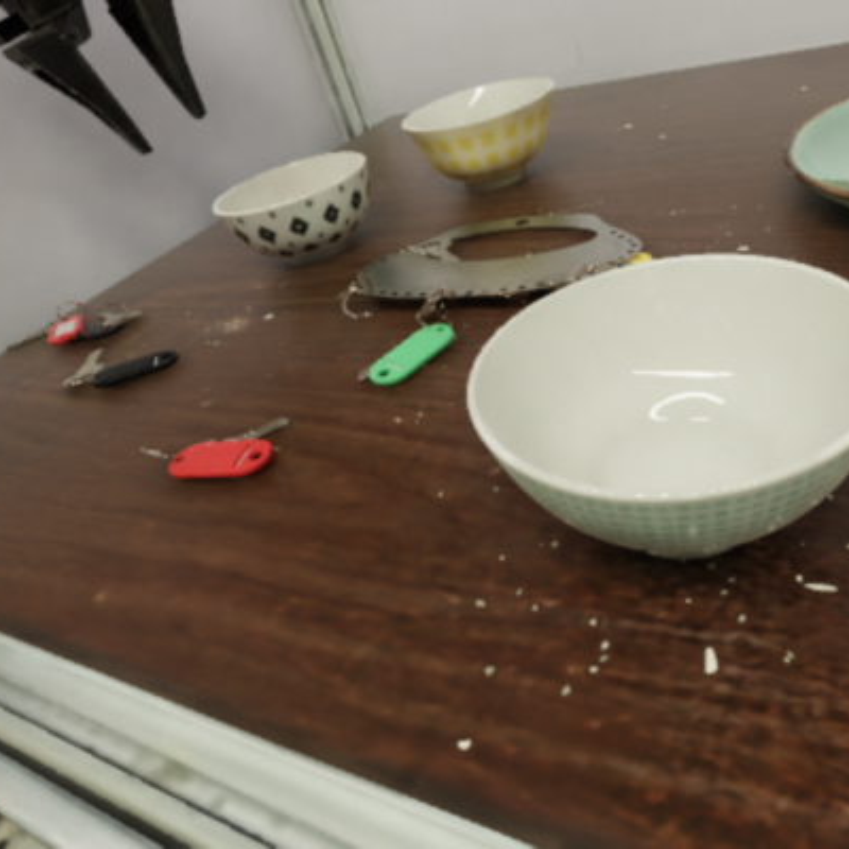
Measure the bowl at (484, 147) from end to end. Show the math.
Real span ≈ 9.3 cm
Opposite edges: (424, 155), (549, 120)
Span in pixels = √((549 - 424)² + (155 - 120)²) = 130 px
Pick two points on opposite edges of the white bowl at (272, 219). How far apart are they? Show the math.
Real span ≈ 9.5 cm
Opposite edges: (233, 235), (369, 190)
Span in pixels = √((369 - 233)² + (235 - 190)²) = 143 px
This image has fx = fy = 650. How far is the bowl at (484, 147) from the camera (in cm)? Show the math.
Distance from the camera = focal length × real span / span in pixels = 650 × 9.3 / 130 = 46.5 cm
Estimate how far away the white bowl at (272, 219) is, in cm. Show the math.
Distance from the camera = focal length × real span / span in pixels = 650 × 9.5 / 143 = 43.2 cm
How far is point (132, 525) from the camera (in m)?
0.268
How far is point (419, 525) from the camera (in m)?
0.229
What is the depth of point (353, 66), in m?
0.825
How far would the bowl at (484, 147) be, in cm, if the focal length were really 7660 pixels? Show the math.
Distance from the camera = focal length × real span / span in pixels = 7660 × 9.3 / 130 = 548.0 cm
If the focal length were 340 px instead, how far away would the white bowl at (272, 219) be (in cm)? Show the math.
Distance from the camera = focal length × real span / span in pixels = 340 × 9.5 / 143 = 22.6 cm
